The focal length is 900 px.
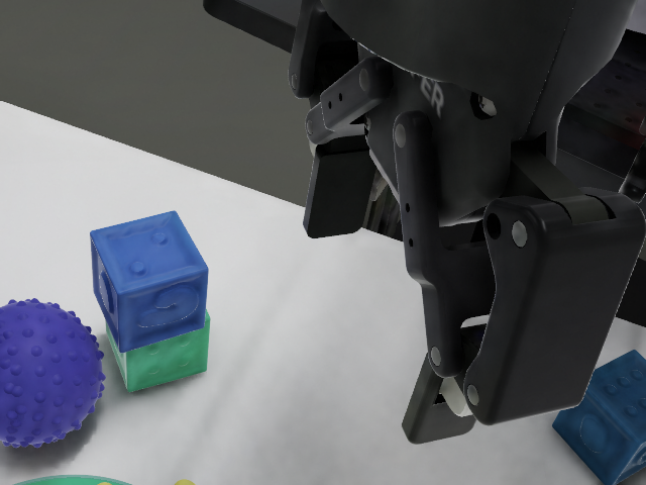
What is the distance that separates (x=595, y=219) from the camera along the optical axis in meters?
0.187

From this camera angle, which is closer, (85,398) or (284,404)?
(85,398)

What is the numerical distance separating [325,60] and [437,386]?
126 millimetres

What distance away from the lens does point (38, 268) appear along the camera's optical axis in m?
0.640

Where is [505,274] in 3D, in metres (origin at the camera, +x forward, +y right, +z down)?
(0.195, 0.040, 0.007)

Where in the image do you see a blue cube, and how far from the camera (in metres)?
(153, 283), 0.502 metres

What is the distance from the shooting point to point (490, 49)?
187 millimetres

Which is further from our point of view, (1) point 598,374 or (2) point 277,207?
(2) point 277,207

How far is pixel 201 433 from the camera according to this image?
1.842 feet

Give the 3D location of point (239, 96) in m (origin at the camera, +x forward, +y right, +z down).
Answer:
(2.067, -0.192, -0.336)

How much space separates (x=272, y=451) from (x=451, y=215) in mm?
365

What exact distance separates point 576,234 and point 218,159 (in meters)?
1.746

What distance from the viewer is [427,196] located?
0.223 metres

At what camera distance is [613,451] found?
1.837 ft

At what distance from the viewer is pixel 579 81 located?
20.1 centimetres

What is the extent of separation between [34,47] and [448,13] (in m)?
2.073

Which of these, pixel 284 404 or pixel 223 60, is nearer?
pixel 284 404

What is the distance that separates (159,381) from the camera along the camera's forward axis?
1.902ft
